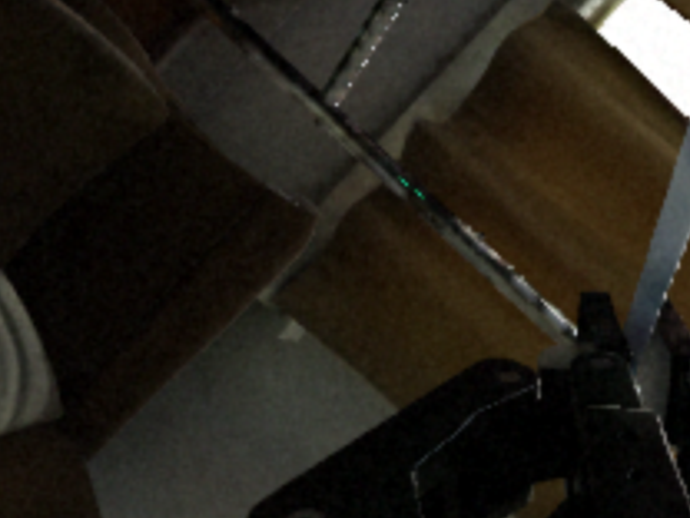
[request] Check which of pixel column 459, row 81 and pixel column 124, row 376 is farther from the camera.
[reply] Pixel column 459, row 81 lies farther out.
[request] Check which of pixel column 160, row 509 and pixel column 558, row 234 is farther from the camera.
[reply] Pixel column 160, row 509 lies farther out.
[request] Check which of pixel column 4, row 214 and pixel column 237, row 297 is farther from the camera.
[reply] Pixel column 237, row 297 lies farther out.
[request] I want to know how far pixel column 104, row 280 is from the camera. A rough figure will do.
[reply] Somewhere near 1.4 meters.
[request] If you measured straight from pixel column 237, row 297 to pixel column 459, row 81 with a ruler, what would you get? A rough figure will do.
[reply] approx 0.7 meters
